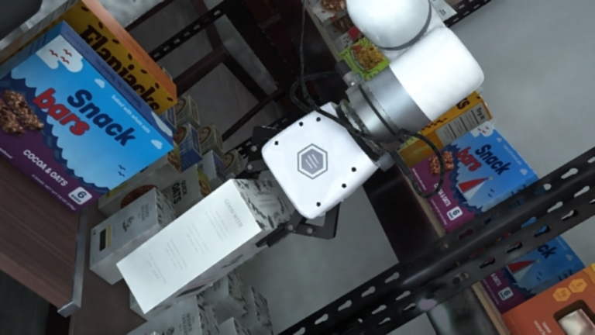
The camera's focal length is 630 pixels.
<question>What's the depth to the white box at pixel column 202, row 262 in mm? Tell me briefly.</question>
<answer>The white box at pixel column 202, row 262 sits about 690 mm away.</answer>
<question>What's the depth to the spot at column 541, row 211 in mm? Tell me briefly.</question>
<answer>The spot at column 541, row 211 sits about 769 mm away.</answer>
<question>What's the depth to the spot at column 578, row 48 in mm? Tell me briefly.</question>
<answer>The spot at column 578, row 48 sits about 1635 mm away.</answer>
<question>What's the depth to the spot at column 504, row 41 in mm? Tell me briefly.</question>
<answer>The spot at column 504, row 41 sits about 1813 mm away.</answer>
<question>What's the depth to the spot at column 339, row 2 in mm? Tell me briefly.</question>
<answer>The spot at column 339, row 2 sits about 1449 mm away.</answer>
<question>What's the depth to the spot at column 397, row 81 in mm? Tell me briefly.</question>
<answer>The spot at column 397, row 81 sits about 648 mm away.</answer>
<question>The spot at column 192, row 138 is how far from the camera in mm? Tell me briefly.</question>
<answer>Approximately 1669 mm.</answer>
